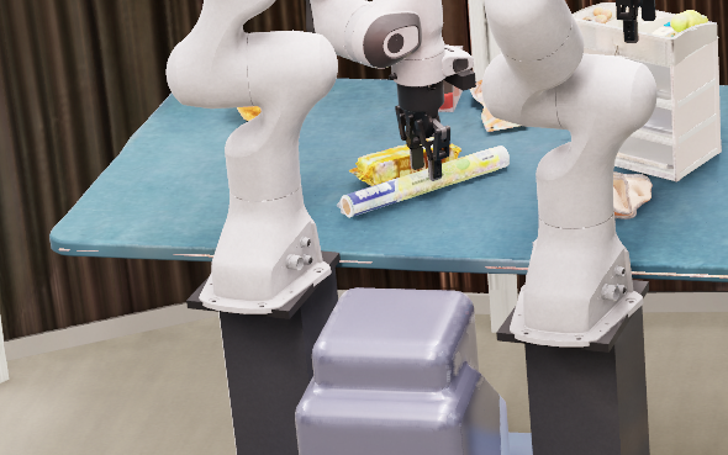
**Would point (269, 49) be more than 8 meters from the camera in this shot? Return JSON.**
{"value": false}

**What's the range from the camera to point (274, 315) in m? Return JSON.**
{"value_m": 4.1}

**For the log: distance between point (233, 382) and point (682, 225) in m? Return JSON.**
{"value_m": 0.7}

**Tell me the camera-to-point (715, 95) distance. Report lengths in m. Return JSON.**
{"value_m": 4.5}

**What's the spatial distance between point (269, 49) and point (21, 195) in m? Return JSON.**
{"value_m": 1.5}

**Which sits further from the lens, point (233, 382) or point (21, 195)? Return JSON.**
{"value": "point (21, 195)"}

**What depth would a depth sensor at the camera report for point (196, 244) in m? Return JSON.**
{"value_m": 4.4}

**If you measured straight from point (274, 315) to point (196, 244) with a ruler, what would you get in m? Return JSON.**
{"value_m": 0.3}

